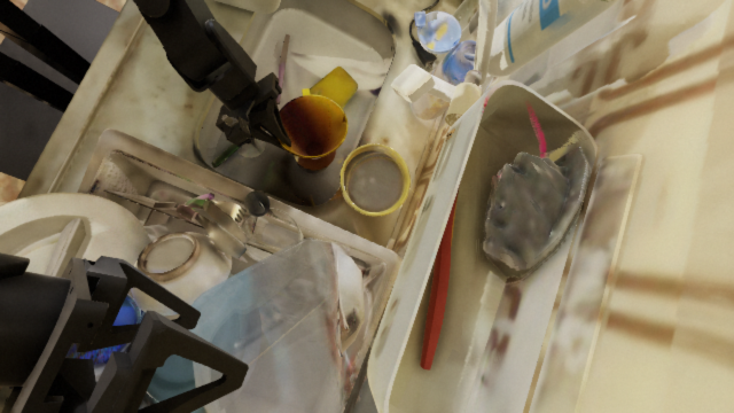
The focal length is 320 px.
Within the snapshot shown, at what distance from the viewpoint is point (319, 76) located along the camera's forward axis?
0.724 meters

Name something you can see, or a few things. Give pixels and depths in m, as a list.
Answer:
- steel wool scourer (521, 221): 0.246 m
- yellow cup (373, 186): 0.533 m
- amber container (326, 126): 0.593 m

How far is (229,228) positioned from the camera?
429mm

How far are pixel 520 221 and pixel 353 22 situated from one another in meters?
0.625

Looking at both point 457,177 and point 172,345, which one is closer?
point 172,345

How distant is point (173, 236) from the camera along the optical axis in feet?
1.418

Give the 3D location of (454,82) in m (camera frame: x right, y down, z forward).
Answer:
(0.132, -0.187, 0.487)

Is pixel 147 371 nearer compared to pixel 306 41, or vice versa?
pixel 147 371

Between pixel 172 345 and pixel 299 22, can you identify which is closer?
pixel 172 345

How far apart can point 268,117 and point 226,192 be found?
0.123 metres

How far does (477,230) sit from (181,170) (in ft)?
1.250

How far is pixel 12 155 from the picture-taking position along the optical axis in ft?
3.167

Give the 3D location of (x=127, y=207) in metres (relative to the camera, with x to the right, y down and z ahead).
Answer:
(-0.350, 0.001, 0.474)

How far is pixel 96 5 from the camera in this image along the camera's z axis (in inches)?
40.90

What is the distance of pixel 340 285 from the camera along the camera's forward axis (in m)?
0.419

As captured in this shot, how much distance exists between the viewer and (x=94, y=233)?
42.7 centimetres

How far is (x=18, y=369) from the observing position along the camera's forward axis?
0.159 metres

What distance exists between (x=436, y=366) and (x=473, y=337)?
3.9cm
